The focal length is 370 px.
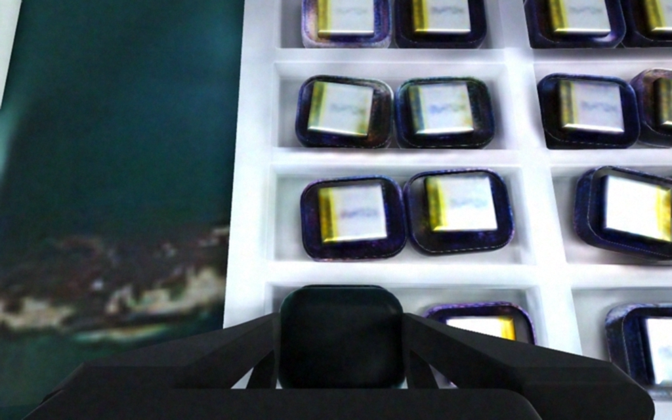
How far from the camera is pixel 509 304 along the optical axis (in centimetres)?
15.3

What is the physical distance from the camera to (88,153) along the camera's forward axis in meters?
0.195

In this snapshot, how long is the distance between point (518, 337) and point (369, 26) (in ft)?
0.529

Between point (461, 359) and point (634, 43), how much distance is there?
20.9 cm

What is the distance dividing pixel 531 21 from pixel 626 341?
0.521 ft

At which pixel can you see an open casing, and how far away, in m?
[361, 213], 0.161 m

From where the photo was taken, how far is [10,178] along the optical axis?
0.192 m

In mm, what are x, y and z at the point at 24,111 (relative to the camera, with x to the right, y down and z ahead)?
(-172, -54, 201)

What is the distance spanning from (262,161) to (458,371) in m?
0.124

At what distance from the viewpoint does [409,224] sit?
163mm

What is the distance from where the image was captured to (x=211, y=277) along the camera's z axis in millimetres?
178

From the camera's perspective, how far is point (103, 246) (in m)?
0.182

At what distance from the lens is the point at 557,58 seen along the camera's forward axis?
0.599ft

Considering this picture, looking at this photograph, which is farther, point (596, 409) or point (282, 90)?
point (282, 90)

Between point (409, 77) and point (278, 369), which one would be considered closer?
point (278, 369)

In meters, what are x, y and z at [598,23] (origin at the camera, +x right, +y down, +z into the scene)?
(0.134, -0.095, 0.186)

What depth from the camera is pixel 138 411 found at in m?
0.049

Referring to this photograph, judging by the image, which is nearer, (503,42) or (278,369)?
(278,369)
